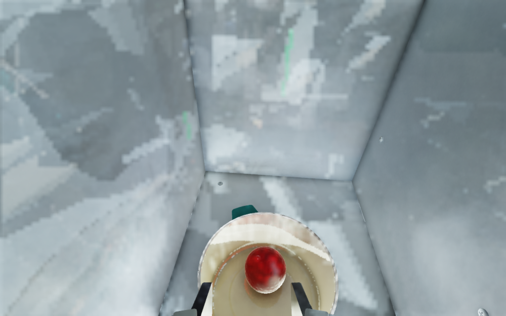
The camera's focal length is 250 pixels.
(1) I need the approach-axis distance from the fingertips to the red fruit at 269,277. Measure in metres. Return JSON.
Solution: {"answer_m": 0.084}
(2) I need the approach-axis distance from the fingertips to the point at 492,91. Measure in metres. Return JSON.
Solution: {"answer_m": 0.008}
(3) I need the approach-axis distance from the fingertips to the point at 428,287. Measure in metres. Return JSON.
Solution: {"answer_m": 0.054}
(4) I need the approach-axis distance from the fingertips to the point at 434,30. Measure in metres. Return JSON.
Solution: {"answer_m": 0.069}
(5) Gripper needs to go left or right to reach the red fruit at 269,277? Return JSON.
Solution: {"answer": "right"}
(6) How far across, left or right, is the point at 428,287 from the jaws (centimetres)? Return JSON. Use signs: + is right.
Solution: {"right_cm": 14.8}
